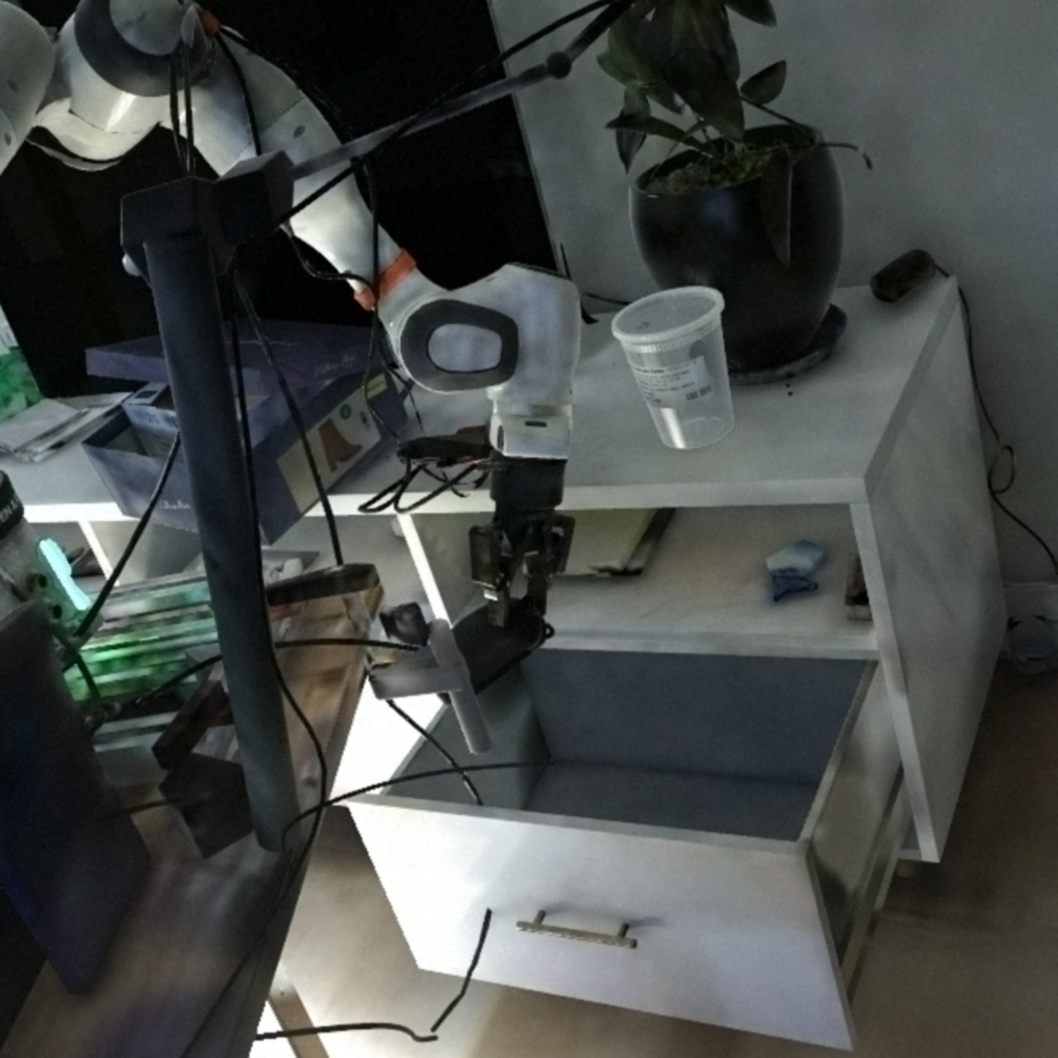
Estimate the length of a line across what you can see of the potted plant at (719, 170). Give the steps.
Actual size ~ 22.6 cm
Edge pixels: (629, 217), (810, 124)
Size in pixels = sqrt((810 - 629)**2 + (217 - 124)**2) = 203 px
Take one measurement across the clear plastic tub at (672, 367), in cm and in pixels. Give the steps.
Actual size ~ 9.0 cm
Edge pixels: (643, 398), (727, 376)
Size in pixels = sqrt((727 - 643)**2 + (398 - 376)**2) = 87 px
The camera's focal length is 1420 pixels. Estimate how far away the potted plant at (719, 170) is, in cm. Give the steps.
Distance from the camera = focal length * actual size / size in pixels = 1420 * 22.6 / 203 = 158.1 cm
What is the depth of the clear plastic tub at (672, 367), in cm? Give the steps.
Distance from the camera = focal length * actual size / size in pixels = 1420 * 9.0 / 87 = 146.9 cm
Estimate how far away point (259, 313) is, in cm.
195.4
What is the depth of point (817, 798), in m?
1.371
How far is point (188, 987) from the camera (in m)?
0.885
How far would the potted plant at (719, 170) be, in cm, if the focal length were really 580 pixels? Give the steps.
Distance from the camera = focal length * actual size / size in pixels = 580 * 22.6 / 203 = 64.6 cm
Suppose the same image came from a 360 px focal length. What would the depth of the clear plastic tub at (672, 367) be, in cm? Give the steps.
Distance from the camera = focal length * actual size / size in pixels = 360 * 9.0 / 87 = 37.2 cm
